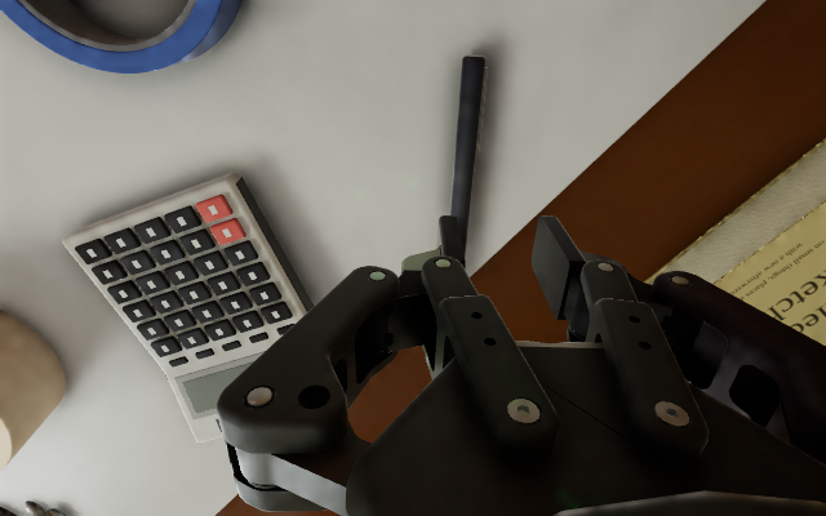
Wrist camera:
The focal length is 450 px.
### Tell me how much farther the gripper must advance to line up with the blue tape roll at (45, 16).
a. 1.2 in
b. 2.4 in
a. 1.2 in

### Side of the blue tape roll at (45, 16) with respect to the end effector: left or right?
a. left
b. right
a. left

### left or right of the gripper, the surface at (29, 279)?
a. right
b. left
b. left

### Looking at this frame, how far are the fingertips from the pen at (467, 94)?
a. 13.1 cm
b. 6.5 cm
b. 6.5 cm

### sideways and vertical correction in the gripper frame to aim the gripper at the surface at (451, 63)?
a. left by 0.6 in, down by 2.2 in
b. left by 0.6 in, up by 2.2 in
b. left by 0.6 in, up by 2.2 in

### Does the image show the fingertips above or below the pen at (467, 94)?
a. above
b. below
b. below

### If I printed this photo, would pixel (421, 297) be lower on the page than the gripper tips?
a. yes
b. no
a. yes

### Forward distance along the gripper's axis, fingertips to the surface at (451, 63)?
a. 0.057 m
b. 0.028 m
a. 0.057 m

